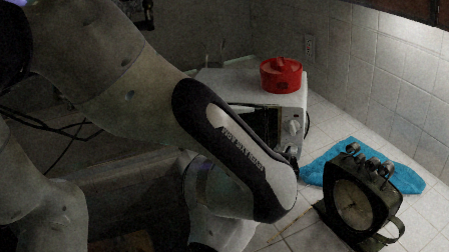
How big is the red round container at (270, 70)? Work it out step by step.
Actual size ≈ 11.2 cm
Edges: (260, 75), (301, 75)
Apparent size = 301 - 260 = 41 px
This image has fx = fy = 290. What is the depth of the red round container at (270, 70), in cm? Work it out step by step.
Depth = focal length * actual size / apparent size = 290 * 11.2 / 41 = 79.2 cm
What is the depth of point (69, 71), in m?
0.26
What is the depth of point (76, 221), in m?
0.39
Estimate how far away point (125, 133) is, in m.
0.31
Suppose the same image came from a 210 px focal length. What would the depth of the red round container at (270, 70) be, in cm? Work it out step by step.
Depth = focal length * actual size / apparent size = 210 * 11.2 / 41 = 57.4 cm
